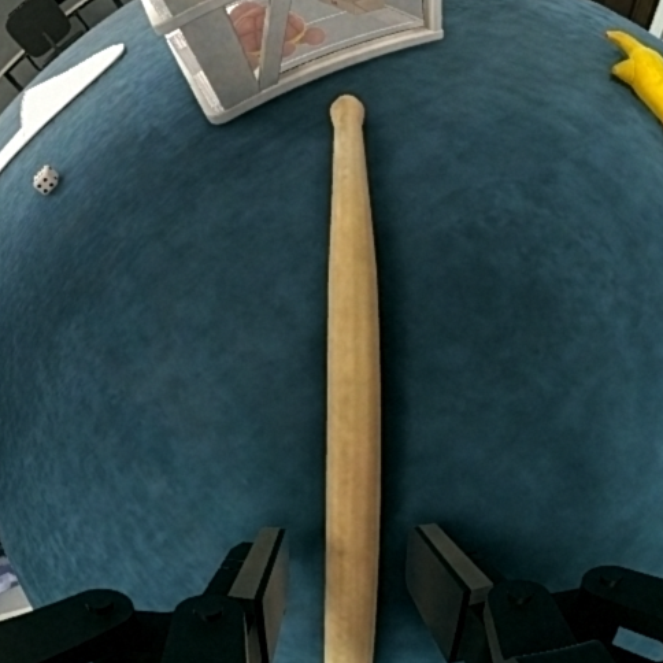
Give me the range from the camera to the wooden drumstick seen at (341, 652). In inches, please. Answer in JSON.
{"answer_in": 2.7}

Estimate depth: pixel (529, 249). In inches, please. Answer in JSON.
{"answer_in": 4.2}

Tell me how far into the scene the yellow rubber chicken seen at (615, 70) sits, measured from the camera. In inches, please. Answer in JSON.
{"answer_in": 4.5}

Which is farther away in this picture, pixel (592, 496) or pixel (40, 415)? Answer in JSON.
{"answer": "pixel (40, 415)"}

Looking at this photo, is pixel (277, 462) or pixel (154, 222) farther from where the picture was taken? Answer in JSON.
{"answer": "pixel (154, 222)"}

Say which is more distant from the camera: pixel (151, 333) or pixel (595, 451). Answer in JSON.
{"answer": "pixel (151, 333)"}

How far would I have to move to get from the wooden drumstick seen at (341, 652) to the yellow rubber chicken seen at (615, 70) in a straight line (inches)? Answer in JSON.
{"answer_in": 12.3}

